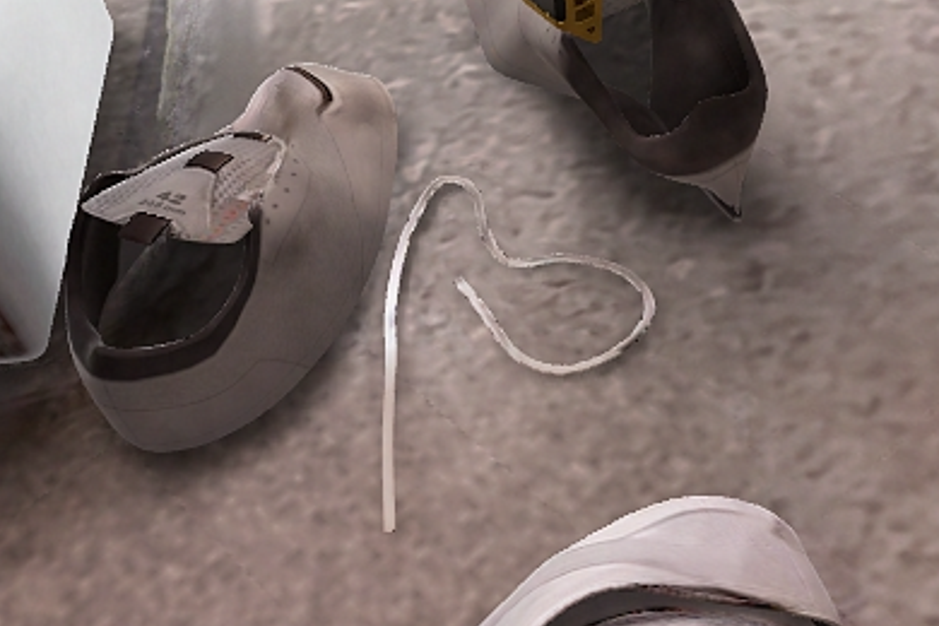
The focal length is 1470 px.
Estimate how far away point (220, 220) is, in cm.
64.9
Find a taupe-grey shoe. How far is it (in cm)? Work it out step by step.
Location: (297, 157)
Edge pixels: (181, 144), (311, 367)
Size in pixels = sqrt((311 - 181)^2 + (367 - 144)^2) = 258 px
Physical size ≈ 12.7 cm
Depth = focal length * physical size / size in pixels = 1470 * 12.7 / 258 = 72.4 cm
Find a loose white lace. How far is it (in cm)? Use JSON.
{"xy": [391, 347], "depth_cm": 70.5}
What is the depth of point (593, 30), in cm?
69.7
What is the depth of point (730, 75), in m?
0.75
